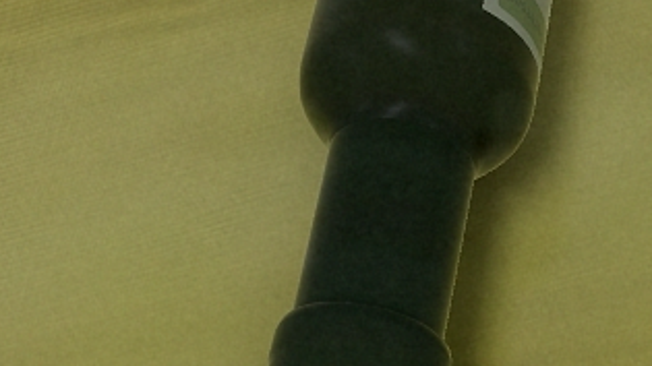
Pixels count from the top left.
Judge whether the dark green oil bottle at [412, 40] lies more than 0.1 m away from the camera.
Yes.
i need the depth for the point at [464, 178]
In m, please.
Roughly 0.272 m.
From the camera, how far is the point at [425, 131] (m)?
Roughly 0.269 m.
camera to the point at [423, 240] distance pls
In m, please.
Roughly 0.259 m.
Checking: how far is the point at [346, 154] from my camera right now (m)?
Roughly 0.271 m.
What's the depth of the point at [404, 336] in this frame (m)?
Roughly 0.246 m.
